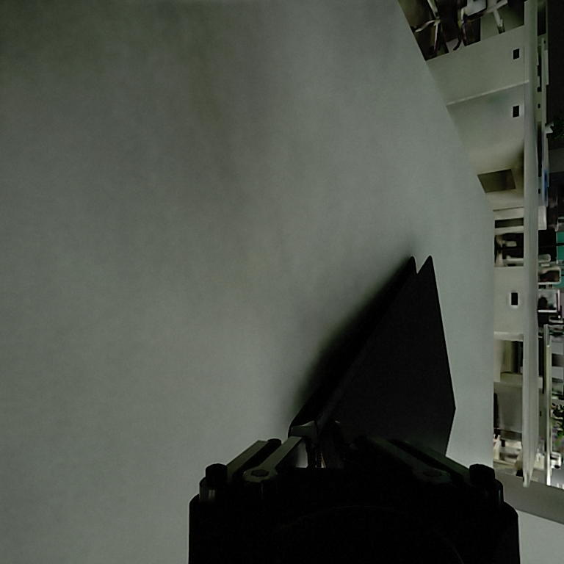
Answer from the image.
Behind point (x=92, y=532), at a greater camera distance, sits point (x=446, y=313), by 45.9 centimeters.
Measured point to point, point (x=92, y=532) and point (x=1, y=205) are 12.6 centimeters apart.
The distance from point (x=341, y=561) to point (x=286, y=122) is 24.7 centimeters.
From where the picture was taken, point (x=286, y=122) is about 25.2 centimeters away.
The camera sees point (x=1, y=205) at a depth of 12.1 centimeters.
